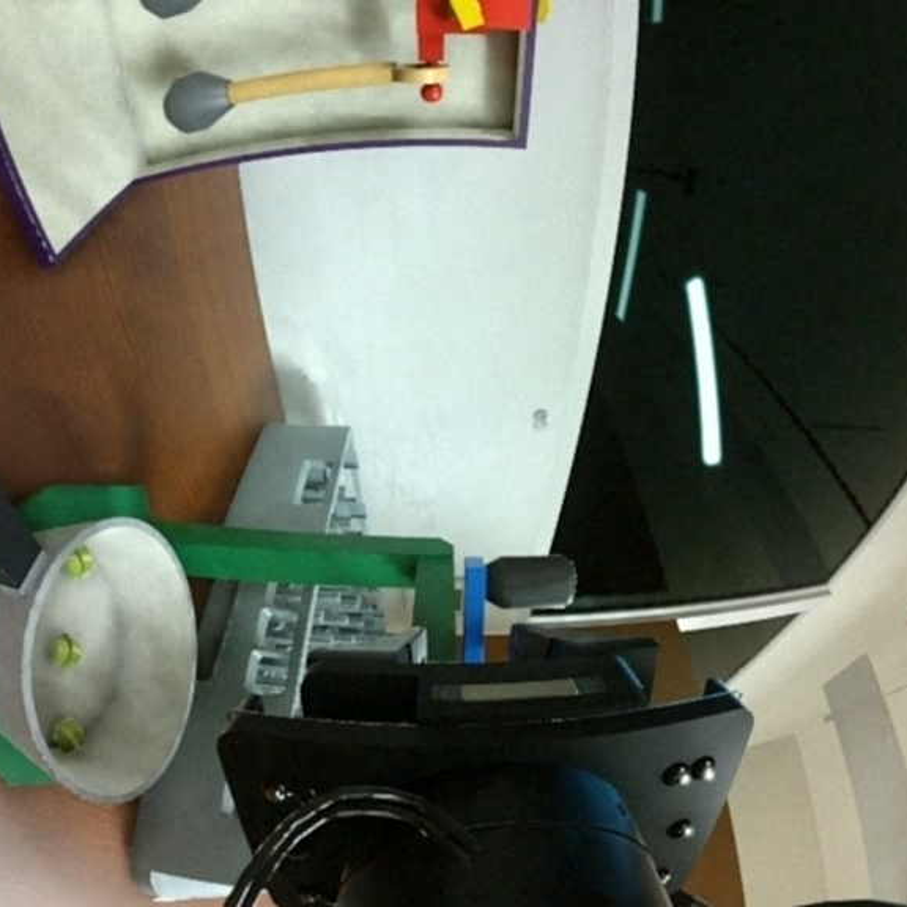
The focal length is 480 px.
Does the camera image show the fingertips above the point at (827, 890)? yes
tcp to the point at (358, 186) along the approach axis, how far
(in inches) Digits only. 10.6
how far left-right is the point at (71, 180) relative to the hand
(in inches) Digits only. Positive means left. 8.0
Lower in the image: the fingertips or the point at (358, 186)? the fingertips
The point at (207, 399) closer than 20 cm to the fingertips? no
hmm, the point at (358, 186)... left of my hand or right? left
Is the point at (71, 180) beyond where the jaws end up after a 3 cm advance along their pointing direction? no
